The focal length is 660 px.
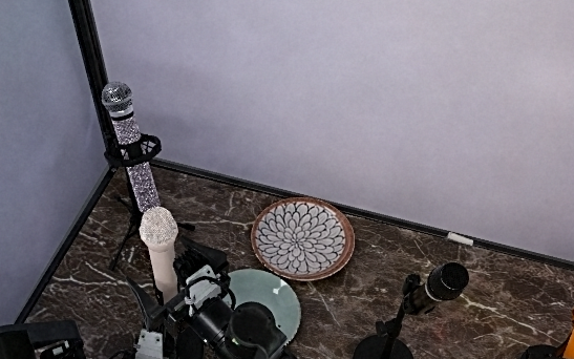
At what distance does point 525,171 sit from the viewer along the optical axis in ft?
4.190

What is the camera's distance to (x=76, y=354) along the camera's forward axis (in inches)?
33.09

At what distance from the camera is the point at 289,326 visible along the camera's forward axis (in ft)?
4.090

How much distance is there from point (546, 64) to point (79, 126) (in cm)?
90.0

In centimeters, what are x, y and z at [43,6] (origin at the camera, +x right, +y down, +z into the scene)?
(-42.6, -30.0, 116.5)

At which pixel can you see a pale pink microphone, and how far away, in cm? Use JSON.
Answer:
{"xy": [162, 229], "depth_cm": 83.0}

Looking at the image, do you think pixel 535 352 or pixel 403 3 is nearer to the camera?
pixel 535 352

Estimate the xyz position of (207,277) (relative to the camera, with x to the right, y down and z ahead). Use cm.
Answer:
(-10.0, 12.4, 81.7)

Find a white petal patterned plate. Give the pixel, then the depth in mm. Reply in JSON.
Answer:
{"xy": [318, 226], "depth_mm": 1423}

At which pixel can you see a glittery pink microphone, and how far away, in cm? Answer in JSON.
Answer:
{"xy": [120, 99], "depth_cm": 104.9}

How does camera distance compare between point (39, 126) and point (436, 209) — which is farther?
point (436, 209)

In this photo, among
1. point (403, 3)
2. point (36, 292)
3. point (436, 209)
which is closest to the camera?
point (403, 3)

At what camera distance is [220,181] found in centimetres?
153.9

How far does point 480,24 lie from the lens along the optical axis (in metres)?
1.087

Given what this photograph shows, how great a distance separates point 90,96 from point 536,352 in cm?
99.5

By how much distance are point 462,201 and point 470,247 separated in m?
0.107

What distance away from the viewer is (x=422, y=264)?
1.377 metres

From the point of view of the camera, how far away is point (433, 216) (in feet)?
4.722

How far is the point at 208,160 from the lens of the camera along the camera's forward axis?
152.1 cm

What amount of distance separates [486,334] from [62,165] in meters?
0.910
